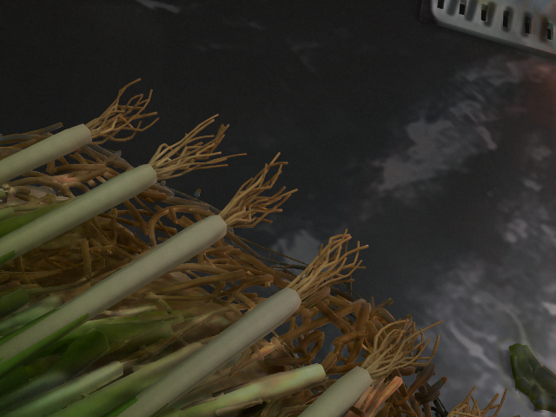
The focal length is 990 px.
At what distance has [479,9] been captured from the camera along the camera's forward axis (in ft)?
1.958

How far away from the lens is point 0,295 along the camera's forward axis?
0.798ft

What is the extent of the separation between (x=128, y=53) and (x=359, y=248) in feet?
0.902

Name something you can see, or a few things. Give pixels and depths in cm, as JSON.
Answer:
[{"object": "green onion roots", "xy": [183, 165], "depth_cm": 25.7}]

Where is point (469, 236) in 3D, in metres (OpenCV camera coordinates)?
(0.084, 0.012, 0.433)

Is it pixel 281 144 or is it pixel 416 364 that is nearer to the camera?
pixel 416 364

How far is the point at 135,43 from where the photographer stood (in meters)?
0.505

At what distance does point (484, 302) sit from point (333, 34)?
0.680 ft

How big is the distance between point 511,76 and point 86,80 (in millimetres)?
235

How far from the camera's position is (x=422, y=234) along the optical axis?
16.87 inches

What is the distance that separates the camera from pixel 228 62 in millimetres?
507

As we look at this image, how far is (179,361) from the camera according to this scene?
228mm

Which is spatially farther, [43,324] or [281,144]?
[281,144]

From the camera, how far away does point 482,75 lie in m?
0.544

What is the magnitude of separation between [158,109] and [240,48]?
0.077 meters

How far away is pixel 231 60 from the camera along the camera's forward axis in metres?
0.509

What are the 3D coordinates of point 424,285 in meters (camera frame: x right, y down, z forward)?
(0.060, 0.031, 0.403)

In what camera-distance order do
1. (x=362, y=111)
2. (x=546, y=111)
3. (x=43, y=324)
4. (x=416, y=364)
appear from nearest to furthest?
(x=43, y=324)
(x=416, y=364)
(x=362, y=111)
(x=546, y=111)
